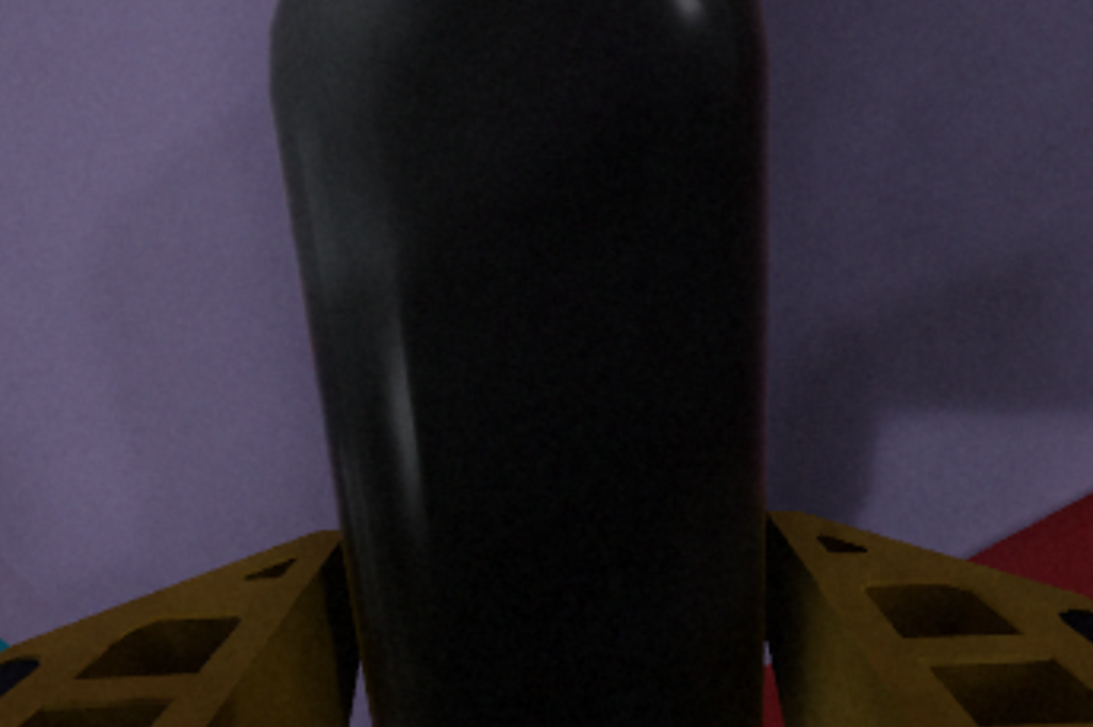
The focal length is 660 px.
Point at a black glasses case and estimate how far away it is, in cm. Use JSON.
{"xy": [583, 39], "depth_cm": 5.4}
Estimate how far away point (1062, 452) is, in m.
0.121
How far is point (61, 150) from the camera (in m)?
0.101
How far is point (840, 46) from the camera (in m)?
0.099
